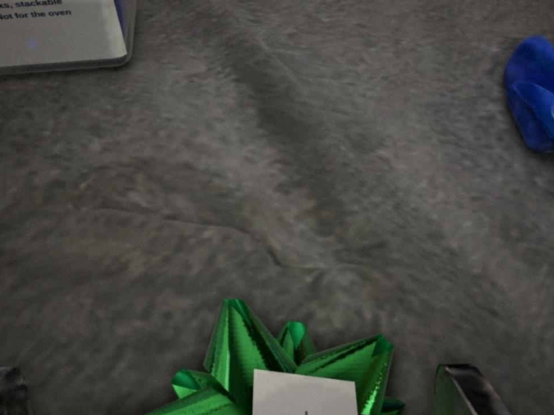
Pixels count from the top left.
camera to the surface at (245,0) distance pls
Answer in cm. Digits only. 23.6
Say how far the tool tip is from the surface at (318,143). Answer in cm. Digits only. 8.9
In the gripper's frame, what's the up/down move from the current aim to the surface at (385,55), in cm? up 6.5
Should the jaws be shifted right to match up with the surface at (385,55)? Yep
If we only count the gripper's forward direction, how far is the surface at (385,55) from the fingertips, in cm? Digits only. 11.6
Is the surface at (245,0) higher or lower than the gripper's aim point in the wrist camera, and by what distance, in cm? up 8.7
